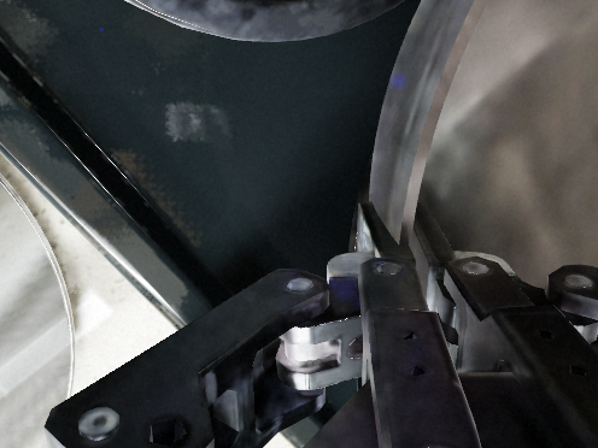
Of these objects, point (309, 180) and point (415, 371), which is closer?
point (415, 371)

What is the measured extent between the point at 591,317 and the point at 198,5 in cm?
14.3

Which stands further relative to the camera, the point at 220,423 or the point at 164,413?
the point at 220,423

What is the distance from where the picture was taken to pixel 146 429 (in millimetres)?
84

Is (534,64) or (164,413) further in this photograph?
(534,64)

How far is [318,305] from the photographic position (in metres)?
0.117

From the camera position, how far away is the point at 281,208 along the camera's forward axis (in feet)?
0.774

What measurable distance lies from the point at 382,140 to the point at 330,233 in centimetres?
9.3

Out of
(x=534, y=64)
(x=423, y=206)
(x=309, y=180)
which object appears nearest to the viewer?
(x=423, y=206)

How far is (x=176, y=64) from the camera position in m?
0.203

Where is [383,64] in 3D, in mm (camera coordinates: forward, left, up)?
(230, -31, 59)

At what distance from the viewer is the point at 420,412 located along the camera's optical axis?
8.2 cm

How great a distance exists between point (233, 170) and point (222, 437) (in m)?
0.127

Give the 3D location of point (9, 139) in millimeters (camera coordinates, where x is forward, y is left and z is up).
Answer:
(182, 86, 25)

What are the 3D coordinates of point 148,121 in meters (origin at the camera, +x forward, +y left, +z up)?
(0.206, 0.050, 0.034)

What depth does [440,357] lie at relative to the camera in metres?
0.093

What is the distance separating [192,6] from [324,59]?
52 mm

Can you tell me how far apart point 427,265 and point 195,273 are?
0.111m

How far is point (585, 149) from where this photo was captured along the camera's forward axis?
22.8 centimetres

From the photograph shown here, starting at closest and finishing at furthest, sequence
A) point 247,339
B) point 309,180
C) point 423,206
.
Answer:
point 247,339 → point 423,206 → point 309,180

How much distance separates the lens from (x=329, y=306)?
0.409 ft

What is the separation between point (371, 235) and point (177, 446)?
79 mm

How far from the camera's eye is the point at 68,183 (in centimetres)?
19.3
